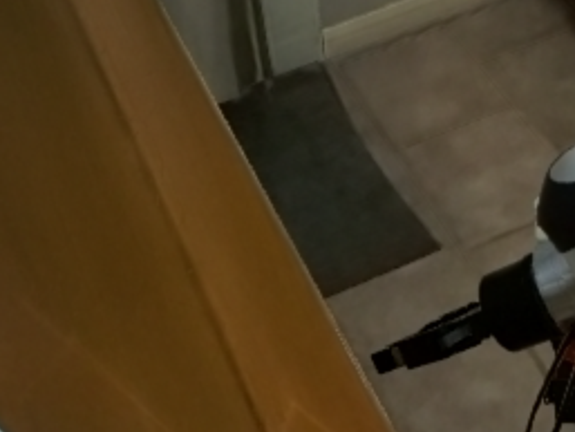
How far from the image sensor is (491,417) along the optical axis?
5.051 feet

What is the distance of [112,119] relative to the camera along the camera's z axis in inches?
32.32

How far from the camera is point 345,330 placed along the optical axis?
5.559 ft

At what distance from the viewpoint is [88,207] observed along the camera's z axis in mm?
758

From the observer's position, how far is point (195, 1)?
1.88 m

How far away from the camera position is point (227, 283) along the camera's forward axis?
0.69 meters

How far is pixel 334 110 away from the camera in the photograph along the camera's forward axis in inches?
81.87
